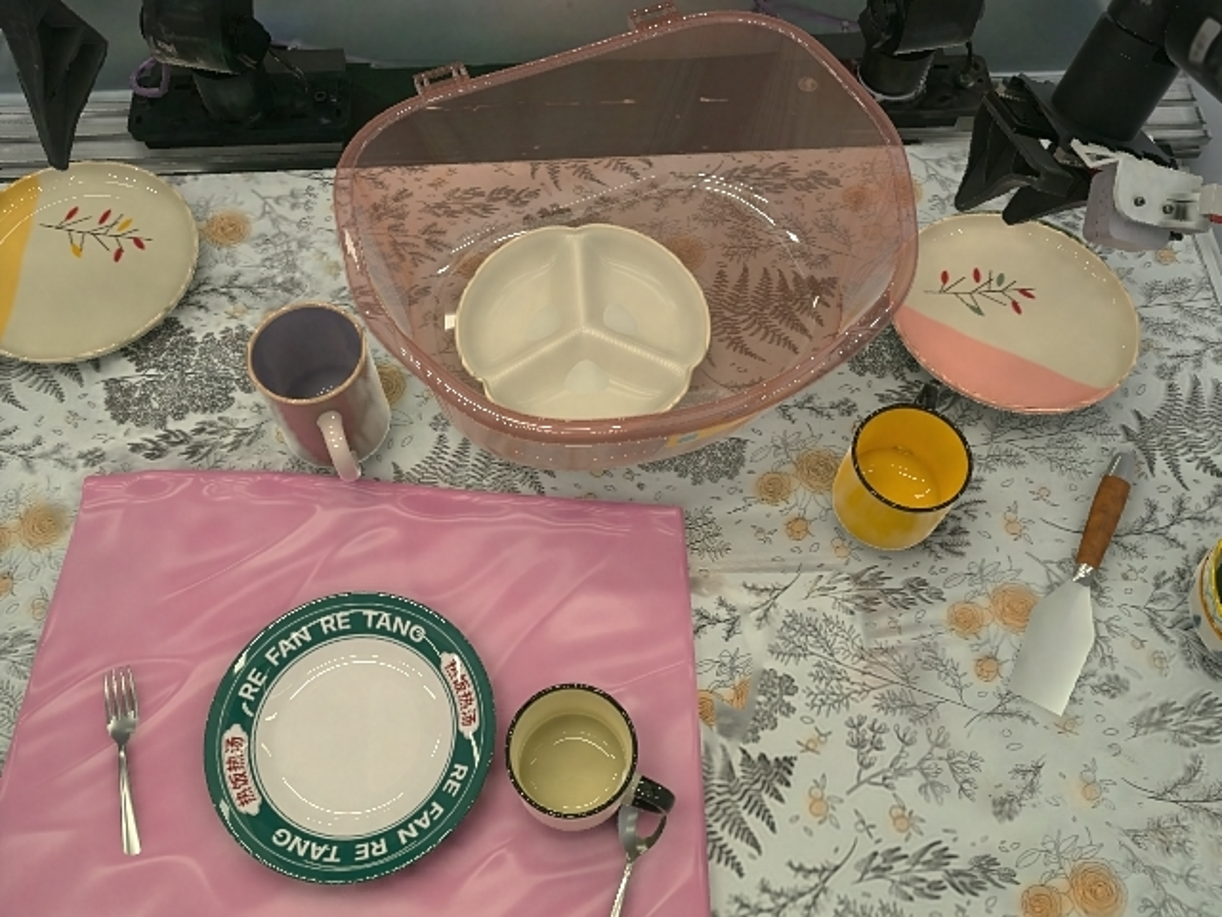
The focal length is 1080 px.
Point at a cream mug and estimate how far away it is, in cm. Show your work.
Location: (562, 726)
Edge pixels: (537, 693), (609, 816)
Size in the image = sqrt((609 - 537)^2 + (816 - 693)^2) = 143 px
True size: about 9.4 cm
Distance from the camera = focal length * true size / size in the image = 1080 * 9.4 / 143 = 71.0 cm
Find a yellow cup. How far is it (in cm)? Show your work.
Location: (900, 493)
Edge pixels: (834, 511), (966, 437)
Size in the image = sqrt((966 - 834)^2 + (511 - 437)^2) = 151 px
True size: about 11.3 cm
Distance from the camera = focal length * true size / size in the image = 1080 * 11.3 / 151 = 80.8 cm
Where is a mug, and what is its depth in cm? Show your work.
Location: (306, 356)
Edge pixels: (283, 307), (360, 462)
Size in the image = sqrt((360 - 283)^2 + (462 - 307)^2) = 173 px
True size: about 13.1 cm
Distance from the camera = focal length * true size / size in the image = 1080 * 13.1 / 173 = 81.8 cm
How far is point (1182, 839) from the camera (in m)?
0.76
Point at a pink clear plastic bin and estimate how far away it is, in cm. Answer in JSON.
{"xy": [716, 144], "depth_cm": 97.8}
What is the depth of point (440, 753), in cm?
76.4
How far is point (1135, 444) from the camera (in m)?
0.90
